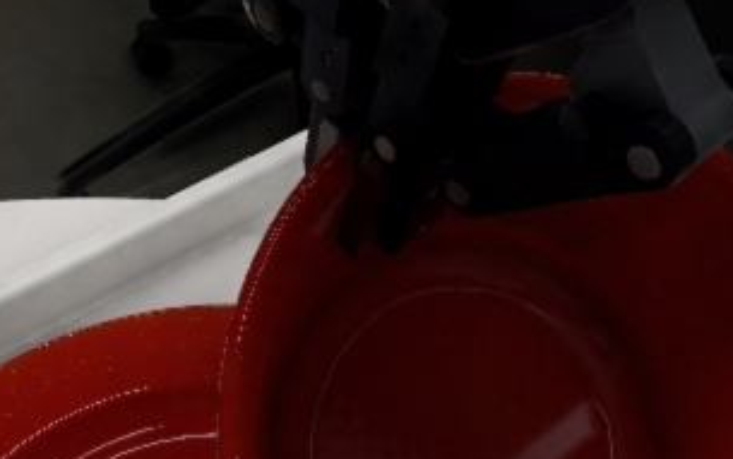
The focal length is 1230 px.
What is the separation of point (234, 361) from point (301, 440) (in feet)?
0.207

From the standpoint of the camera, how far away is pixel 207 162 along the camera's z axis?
1.821 metres

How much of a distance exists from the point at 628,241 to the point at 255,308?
0.119 m

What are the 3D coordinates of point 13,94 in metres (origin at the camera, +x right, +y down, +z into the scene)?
(-0.570, -0.217, 1.970)

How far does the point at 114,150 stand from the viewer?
5.423 ft

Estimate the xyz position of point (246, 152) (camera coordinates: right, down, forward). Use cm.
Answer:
(-18.0, -11.5, 183.6)

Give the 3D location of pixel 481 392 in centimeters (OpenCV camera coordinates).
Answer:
(2.9, 4.1, 30.8)

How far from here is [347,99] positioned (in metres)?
0.241

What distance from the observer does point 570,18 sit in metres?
0.183

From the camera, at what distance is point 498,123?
9.03 inches

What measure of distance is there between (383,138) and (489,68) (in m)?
0.025

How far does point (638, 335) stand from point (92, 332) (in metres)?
0.250

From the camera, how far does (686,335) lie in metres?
0.318

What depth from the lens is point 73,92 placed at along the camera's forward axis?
1970mm

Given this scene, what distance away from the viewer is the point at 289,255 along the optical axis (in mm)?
239

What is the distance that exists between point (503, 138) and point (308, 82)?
0.044 metres

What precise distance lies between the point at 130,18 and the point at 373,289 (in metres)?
1.927

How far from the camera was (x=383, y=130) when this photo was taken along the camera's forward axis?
23.5cm
